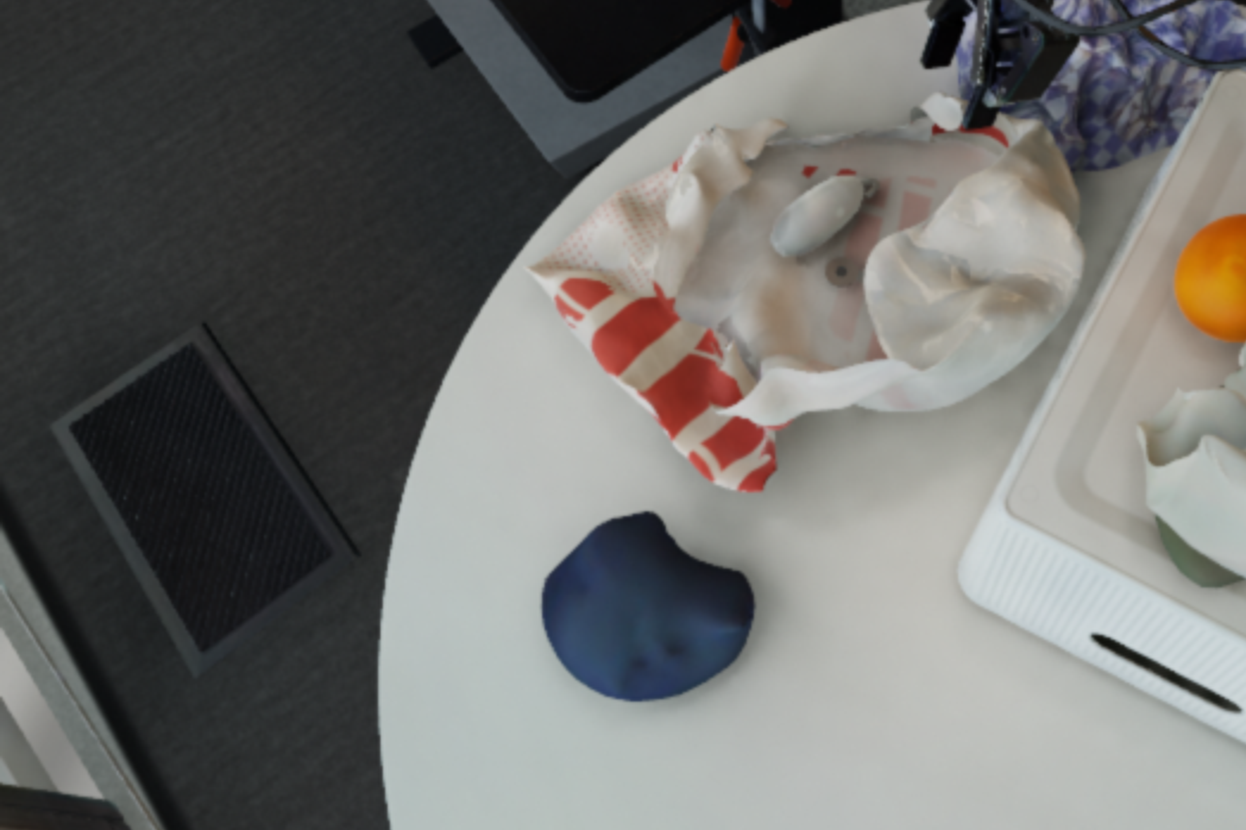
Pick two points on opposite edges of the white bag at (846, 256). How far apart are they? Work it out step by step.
Actual span ≈ 34.4 cm
Endpoints: (640, 404), (1036, 121)
Span in pixels = sqrt((1036 - 640)^2 + (404 - 121)^2) = 487 px
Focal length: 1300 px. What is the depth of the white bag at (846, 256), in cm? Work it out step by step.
Depth = focal length * actual span / span in pixels = 1300 * 34.4 / 487 = 91.8 cm
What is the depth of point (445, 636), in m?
0.90
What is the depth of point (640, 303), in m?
0.94
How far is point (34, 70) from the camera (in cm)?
207.7
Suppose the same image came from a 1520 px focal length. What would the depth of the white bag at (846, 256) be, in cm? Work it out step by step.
Depth = focal length * actual span / span in pixels = 1520 * 34.4 / 487 = 107.4 cm
